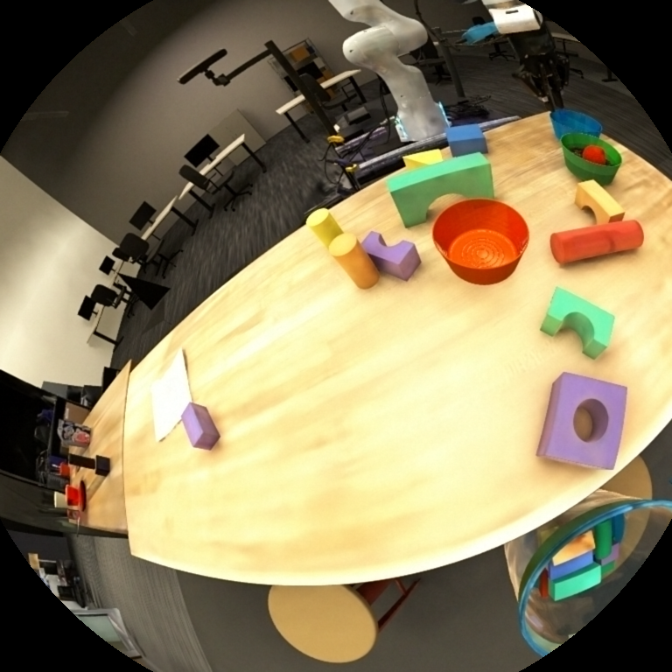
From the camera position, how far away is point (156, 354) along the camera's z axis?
63.7 centimetres

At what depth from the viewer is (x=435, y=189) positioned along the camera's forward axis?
308 millimetres

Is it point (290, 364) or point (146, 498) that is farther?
point (146, 498)

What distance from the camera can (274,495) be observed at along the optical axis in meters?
0.29

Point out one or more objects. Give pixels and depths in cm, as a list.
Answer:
- small green block (556, 318): 19.0 cm
- orange bowl (467, 243): 30.9 cm
- purple notched block (404, 262): 31.2 cm
- red cylinder (560, 242): 21.3 cm

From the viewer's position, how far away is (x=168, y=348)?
0.60 metres

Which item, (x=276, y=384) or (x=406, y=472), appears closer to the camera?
(x=406, y=472)

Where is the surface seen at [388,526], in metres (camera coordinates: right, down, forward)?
(0.055, 0.197, 0.220)

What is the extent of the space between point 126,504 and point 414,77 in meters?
1.41

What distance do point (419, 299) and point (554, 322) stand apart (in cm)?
16.6

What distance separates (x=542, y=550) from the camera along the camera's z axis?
16.8cm

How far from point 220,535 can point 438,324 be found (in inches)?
17.38

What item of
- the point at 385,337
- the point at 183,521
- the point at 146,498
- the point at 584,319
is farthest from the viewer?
the point at 146,498

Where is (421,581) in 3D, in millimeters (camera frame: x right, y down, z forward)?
(397, 1142, 802)

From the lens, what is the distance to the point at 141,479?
459 millimetres

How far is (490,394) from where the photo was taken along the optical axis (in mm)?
231

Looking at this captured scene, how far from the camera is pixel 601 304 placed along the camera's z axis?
0.19 meters

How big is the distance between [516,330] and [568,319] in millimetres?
62
